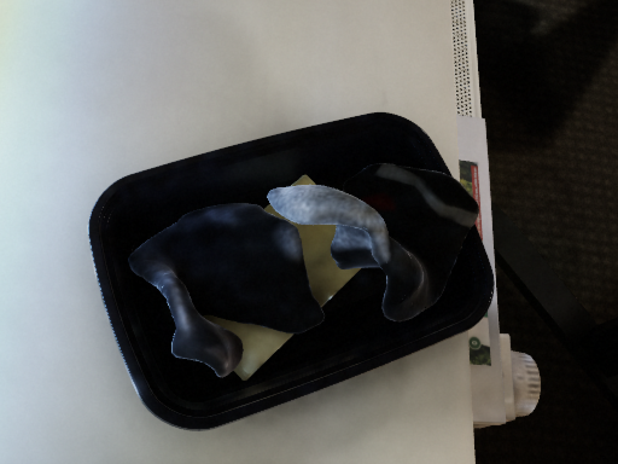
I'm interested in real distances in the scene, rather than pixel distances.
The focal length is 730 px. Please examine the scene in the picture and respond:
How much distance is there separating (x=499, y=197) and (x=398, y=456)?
42.83 inches

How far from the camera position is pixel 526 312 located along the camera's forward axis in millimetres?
1379

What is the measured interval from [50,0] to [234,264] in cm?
23.4

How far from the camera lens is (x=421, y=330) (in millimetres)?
428

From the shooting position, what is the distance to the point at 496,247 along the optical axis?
4.343ft

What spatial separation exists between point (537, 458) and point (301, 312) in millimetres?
1023

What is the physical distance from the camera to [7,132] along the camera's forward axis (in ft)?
1.489

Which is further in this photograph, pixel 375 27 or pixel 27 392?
pixel 375 27

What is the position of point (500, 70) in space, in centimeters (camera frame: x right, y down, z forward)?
(41.2, -34.7, 157.3)

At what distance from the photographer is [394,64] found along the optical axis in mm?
538

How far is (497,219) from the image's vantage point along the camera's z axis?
1.350 metres

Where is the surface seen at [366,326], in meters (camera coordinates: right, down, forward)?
(0.036, 0.060, 0.460)

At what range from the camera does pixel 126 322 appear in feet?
1.275

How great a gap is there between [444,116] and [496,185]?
97.4cm

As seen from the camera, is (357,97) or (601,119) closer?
(357,97)

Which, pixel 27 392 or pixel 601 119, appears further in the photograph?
pixel 601 119

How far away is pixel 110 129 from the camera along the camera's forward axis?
47.0 centimetres
